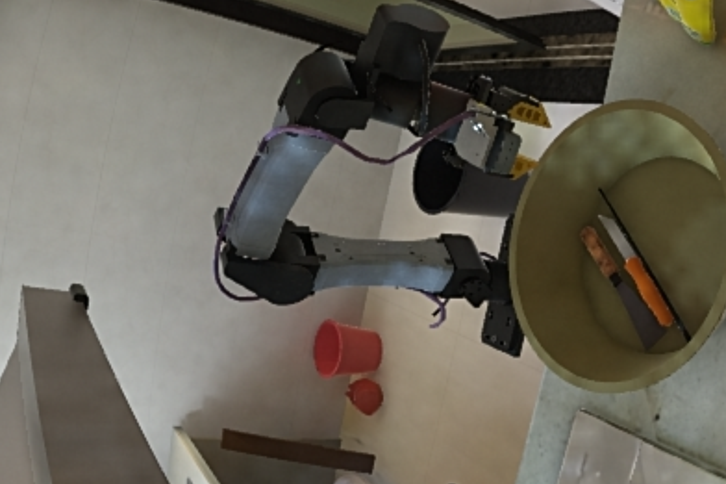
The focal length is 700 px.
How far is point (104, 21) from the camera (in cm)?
203.6
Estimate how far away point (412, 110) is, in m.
0.706
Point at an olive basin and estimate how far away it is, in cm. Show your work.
Location: (689, 223)
Edge pixels: (628, 100), (628, 393)
Span in pixels = 393 - 100 = 293 px
Actual span ~ 34.3 cm
Distance from the camera = focal length * actual span / span in pixels = 700 * 34.3 / 293 = 81.9 cm
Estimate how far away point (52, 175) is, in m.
2.042
